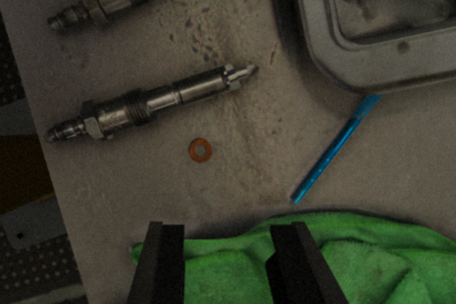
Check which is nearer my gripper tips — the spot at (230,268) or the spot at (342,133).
The spot at (230,268) is the nearer one.

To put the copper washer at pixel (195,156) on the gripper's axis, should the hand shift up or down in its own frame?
For pointing at the copper washer at pixel (195,156), the required vertical shift in the gripper's own frame is down.

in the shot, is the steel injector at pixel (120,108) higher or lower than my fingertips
In the shot, the steel injector at pixel (120,108) appears higher than the fingertips.

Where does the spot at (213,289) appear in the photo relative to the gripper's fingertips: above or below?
In the photo, the spot at (213,289) is below the gripper's fingertips.

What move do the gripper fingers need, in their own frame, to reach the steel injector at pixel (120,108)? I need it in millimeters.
Head 56 mm left, 17 mm up and 96 mm forward.

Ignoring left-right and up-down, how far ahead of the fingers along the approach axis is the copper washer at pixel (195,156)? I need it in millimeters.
The copper washer at pixel (195,156) is 98 mm ahead.

